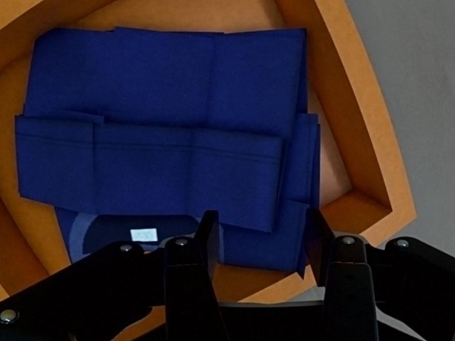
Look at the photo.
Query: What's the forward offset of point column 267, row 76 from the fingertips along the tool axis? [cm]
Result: 8.7 centimeters.
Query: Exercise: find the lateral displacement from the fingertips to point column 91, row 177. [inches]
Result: Left: 4.9 inches.
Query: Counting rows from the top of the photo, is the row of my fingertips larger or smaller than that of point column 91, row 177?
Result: Larger.
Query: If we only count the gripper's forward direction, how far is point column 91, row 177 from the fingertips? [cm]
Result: 5.9 centimeters.
